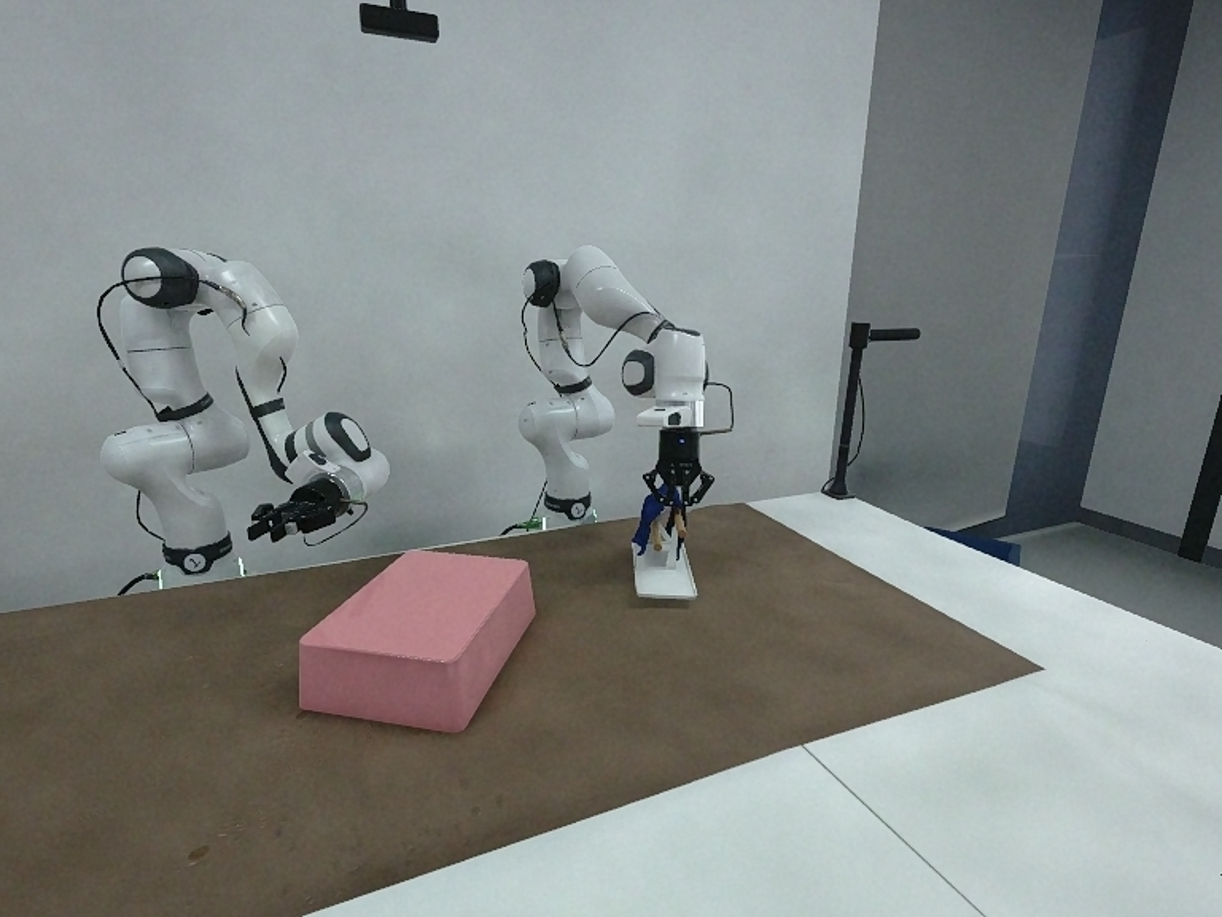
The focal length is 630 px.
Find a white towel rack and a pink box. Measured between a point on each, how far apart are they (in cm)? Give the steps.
White towel rack: at (659, 562), depth ≈ 125.8 cm
Pink box: at (404, 629), depth ≈ 86.6 cm
Difference across the image ≈ 38.1 cm
Depth difference = 125.8 − 86.6 = 39.2 cm
Straight-line distance = √(difference across the image² + depth difference²) = √(38.1² + 39.2²) = 54.7 cm
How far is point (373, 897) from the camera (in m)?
0.60
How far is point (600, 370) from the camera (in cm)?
203.4
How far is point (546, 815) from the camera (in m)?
0.69
